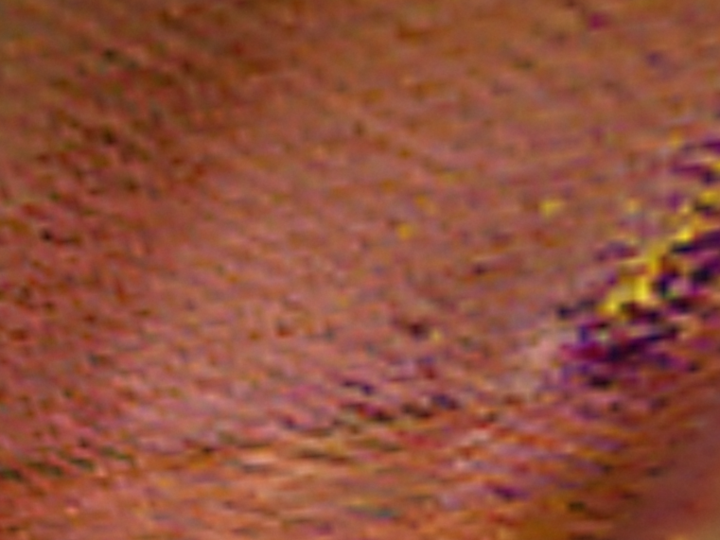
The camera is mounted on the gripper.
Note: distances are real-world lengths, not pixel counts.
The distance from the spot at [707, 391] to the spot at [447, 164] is 4.9 cm.
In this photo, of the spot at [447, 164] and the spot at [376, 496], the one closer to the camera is the spot at [447, 164].
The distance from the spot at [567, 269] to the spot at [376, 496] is 4.5 cm.
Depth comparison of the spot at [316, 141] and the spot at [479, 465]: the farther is the spot at [479, 465].
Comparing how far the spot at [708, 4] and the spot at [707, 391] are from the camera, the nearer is the spot at [708, 4].
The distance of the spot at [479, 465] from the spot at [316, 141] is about 5.4 cm.
